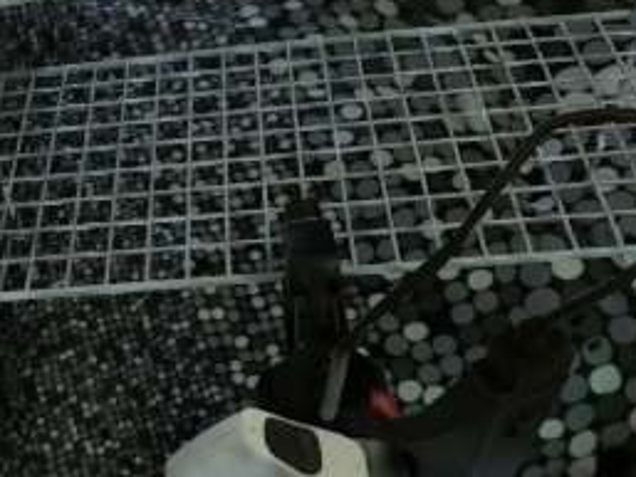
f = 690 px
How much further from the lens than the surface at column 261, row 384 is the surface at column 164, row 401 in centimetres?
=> Taking the surface at column 261, row 384 as the reference, the surface at column 164, row 401 is farther away by 26.6 cm.
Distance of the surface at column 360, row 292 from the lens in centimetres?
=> The distance between the camera and the surface at column 360, row 292 comes out to 70.5 cm.
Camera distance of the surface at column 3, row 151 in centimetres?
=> Looking through the camera, the surface at column 3, row 151 is about 81.0 cm away.
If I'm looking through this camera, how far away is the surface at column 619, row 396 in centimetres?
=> The surface at column 619, row 396 is at a depth of 69.4 cm.
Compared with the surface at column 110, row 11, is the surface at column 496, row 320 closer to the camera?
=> yes
